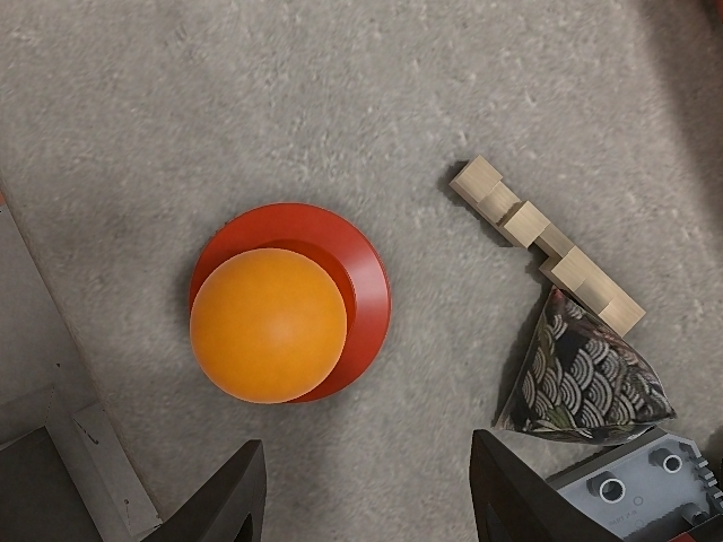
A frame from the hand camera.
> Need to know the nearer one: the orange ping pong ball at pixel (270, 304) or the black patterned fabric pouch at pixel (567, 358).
Should be the orange ping pong ball.
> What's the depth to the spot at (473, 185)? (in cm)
Looks like 16.3 cm.
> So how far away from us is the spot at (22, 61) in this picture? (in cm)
Depth: 17.2 cm.
